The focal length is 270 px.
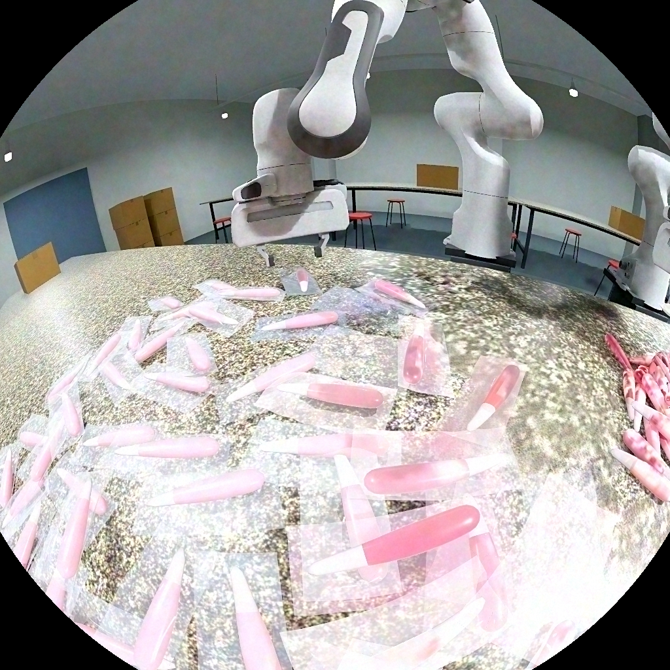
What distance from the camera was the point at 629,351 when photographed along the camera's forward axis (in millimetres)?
233

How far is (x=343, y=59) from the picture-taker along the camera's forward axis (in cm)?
19.0

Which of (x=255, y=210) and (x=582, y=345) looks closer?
(x=582, y=345)

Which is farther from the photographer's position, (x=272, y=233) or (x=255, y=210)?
(x=272, y=233)

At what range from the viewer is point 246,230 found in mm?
387

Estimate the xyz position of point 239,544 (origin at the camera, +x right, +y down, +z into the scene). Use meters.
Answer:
(-0.064, 0.140, 0.132)

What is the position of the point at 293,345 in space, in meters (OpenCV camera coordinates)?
(-0.049, 0.013, 0.312)

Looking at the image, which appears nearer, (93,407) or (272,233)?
(93,407)

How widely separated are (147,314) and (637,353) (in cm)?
86.2

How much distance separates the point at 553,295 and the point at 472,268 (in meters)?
0.177

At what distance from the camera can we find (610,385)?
198 millimetres

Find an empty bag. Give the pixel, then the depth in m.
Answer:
(376,311), 0.334 m

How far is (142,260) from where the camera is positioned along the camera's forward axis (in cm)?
83.4

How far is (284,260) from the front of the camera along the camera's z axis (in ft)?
1.897

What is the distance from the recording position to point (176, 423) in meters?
0.219

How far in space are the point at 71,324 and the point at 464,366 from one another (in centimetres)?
81.6

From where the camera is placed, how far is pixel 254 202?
0.359m

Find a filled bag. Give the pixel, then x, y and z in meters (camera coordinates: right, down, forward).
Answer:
(290, 280), at (-0.073, -0.091, 0.434)

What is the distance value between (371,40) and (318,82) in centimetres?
9.5
